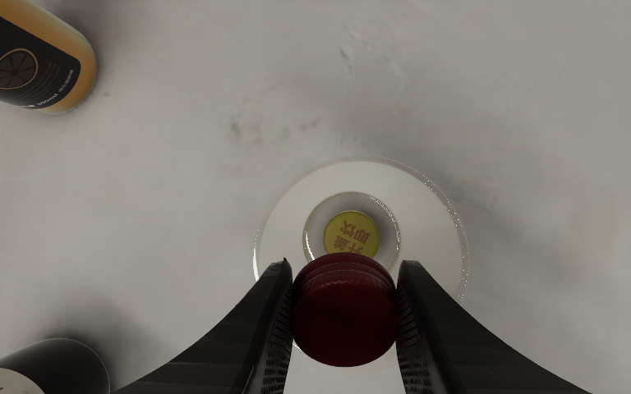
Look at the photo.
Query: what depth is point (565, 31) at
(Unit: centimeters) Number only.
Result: 25
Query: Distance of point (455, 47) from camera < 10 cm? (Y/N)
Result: N
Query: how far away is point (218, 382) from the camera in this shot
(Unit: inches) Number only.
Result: 3
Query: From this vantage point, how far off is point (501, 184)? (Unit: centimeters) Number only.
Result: 25
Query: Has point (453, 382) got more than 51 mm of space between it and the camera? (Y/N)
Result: Y
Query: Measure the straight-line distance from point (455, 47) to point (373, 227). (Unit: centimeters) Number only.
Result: 11
